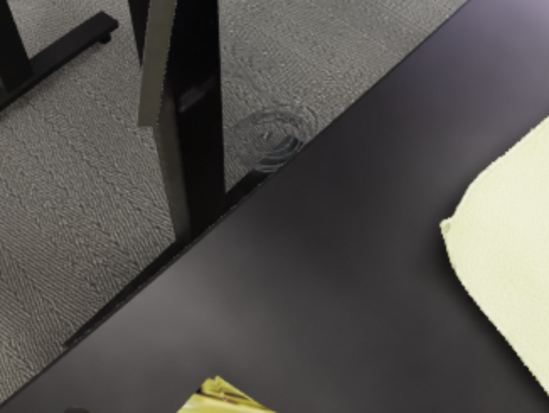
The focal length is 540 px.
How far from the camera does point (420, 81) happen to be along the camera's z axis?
29.7cm

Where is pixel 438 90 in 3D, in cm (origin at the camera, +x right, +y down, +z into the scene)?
(9.4, -6.5, 29.5)

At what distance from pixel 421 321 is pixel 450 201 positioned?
2.53 inches

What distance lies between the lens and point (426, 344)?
0.220 metres

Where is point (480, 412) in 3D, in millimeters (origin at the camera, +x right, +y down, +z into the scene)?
(87, 86, 206)

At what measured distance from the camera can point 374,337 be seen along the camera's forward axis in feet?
0.725

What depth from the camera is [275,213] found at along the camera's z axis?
0.817ft

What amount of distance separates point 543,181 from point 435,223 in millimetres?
70

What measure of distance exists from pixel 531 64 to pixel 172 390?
0.922 feet

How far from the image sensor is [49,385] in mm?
201

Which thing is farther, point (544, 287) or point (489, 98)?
point (489, 98)

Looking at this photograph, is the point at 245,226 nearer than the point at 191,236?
Yes

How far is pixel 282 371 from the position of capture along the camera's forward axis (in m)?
0.212

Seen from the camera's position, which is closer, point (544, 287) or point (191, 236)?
point (544, 287)

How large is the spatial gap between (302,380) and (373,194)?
0.095 metres

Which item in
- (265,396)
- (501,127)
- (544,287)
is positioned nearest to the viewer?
(265,396)

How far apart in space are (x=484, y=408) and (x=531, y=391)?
0.024 meters

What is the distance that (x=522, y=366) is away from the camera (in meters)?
0.216

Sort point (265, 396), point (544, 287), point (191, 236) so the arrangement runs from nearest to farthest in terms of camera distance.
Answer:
point (265, 396), point (544, 287), point (191, 236)

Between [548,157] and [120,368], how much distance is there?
0.782ft

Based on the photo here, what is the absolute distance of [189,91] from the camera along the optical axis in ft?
1.963

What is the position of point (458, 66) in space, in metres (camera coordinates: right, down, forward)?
(0.112, -0.082, 0.306)

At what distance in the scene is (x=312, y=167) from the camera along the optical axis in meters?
0.263
